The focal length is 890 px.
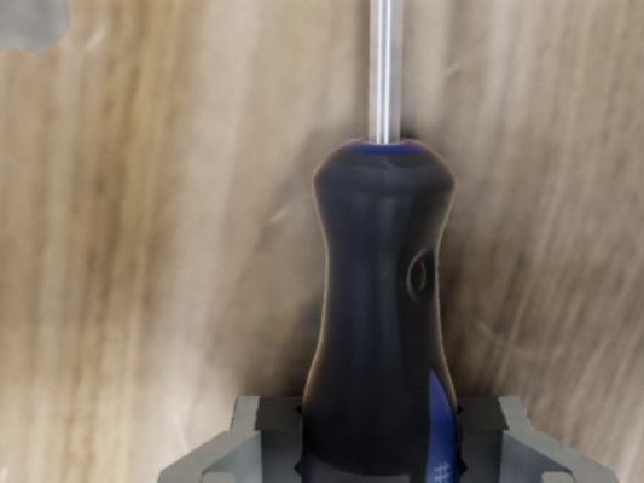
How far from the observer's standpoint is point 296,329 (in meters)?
0.20

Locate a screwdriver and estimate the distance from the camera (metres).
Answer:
[382, 257], 0.166 metres

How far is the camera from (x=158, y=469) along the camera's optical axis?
211mm

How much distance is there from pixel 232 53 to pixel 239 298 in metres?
0.05

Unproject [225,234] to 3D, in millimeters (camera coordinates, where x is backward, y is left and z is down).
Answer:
(-193, 21, -1)

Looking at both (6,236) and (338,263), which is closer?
(338,263)

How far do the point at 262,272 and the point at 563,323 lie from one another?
0.227ft

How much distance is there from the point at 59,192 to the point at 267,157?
45 mm

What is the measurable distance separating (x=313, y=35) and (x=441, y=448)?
0.287ft

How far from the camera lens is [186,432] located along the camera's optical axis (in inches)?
8.20

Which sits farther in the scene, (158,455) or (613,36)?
(158,455)

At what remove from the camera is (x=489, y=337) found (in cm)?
20.2

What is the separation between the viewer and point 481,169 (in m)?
0.19

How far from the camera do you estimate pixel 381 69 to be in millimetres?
165

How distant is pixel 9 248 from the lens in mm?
194

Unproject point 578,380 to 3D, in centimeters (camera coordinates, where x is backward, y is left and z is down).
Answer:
(-20.5, -5.9, 3.2)

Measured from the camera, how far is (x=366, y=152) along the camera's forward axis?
0.17m

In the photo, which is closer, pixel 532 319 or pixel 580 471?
pixel 580 471
